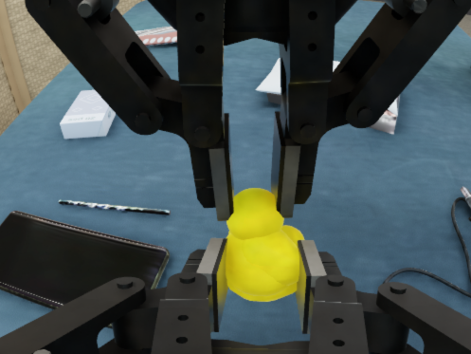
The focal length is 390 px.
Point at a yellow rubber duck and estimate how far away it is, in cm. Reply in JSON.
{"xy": [271, 246], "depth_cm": 14.4}
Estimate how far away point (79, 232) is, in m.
0.291
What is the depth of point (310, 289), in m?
0.122
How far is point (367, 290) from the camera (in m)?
0.272
